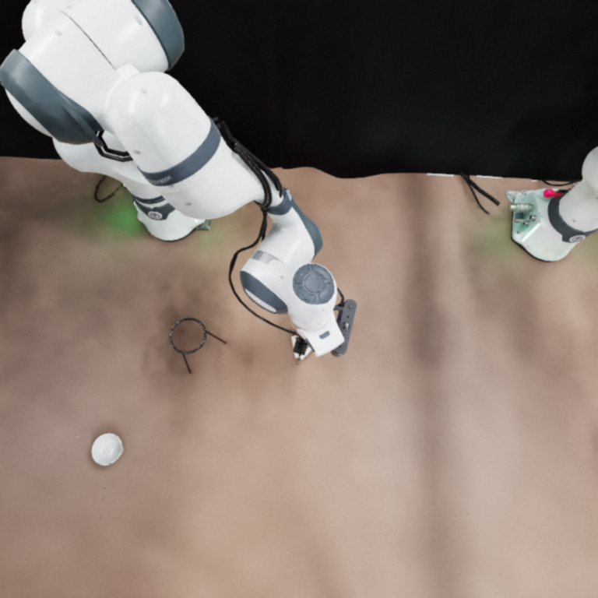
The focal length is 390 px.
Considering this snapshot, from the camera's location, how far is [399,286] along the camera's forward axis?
3.441 ft

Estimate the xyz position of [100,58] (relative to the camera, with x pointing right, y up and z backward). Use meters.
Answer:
(-0.217, 0.262, -0.425)

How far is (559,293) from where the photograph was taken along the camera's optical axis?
1.055 metres

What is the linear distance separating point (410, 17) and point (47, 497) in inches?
49.09

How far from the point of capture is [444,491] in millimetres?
886

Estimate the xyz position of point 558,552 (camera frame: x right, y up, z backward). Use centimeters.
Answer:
(56.9, -55.5, -85.3)

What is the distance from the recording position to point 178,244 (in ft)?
3.516

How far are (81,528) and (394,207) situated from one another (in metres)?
1.106

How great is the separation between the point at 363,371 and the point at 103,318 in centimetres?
67.4

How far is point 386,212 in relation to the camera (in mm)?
1123

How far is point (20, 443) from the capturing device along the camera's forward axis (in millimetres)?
895

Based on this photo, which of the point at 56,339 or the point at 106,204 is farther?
the point at 106,204

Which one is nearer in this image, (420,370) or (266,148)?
(420,370)

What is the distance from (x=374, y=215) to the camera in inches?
44.05

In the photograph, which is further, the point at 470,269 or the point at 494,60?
the point at 470,269

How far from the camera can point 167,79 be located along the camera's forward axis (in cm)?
43.1
